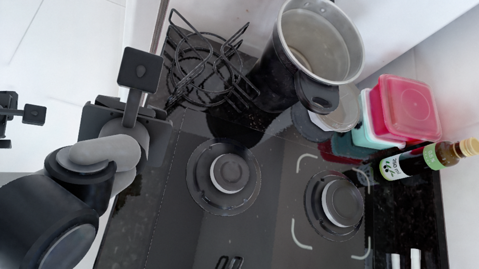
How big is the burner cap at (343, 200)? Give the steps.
Real size ≈ 9.1 cm
Edge pixels: (334, 181), (355, 224)
Size in the image = sqrt((355 - 334)^2 + (224 - 181)^2) = 48 px
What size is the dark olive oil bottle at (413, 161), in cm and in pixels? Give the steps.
Real size ≈ 18.1 cm
Edge pixels: (376, 171), (460, 150)
Size in the image = sqrt((460 - 376)^2 + (171 - 150)^2) = 87 px
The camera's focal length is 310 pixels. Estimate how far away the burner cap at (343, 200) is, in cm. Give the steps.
Distance from the camera = focal length * real size / size in the image = 310 * 9.1 / 48 = 58.8 cm
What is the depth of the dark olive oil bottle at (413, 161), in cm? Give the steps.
Distance from the camera = focal length * real size / size in the image = 310 * 18.1 / 87 = 64.5 cm
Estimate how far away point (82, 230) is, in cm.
22.4
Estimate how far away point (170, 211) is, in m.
0.521
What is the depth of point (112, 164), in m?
0.288
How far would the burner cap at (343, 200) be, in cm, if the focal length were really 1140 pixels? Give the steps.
Distance from the camera = focal length * real size / size in the image = 1140 * 9.1 / 48 = 216.1 cm
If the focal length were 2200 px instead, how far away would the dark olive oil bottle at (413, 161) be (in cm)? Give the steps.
Distance from the camera = focal length * real size / size in the image = 2200 * 18.1 / 87 = 457.7 cm
